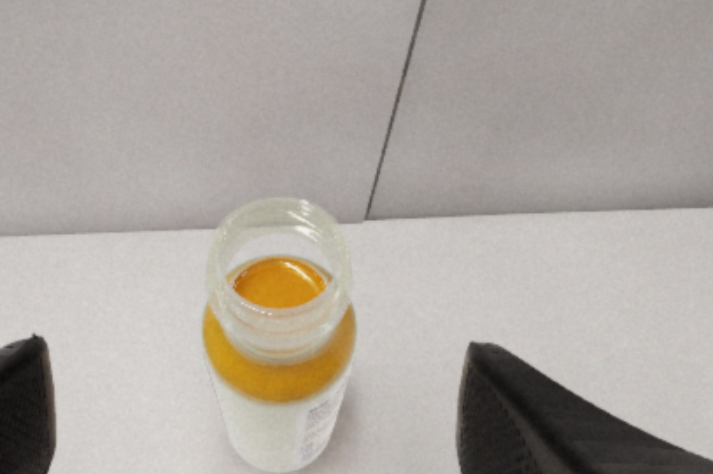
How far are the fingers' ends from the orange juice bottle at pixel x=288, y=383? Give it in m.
0.087 m
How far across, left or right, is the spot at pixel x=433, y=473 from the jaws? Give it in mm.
79 mm to the right
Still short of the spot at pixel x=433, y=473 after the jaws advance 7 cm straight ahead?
yes
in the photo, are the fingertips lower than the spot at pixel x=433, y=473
no
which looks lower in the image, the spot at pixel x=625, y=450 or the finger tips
the spot at pixel x=625, y=450
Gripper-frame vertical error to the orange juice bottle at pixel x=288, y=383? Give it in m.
0.043 m down
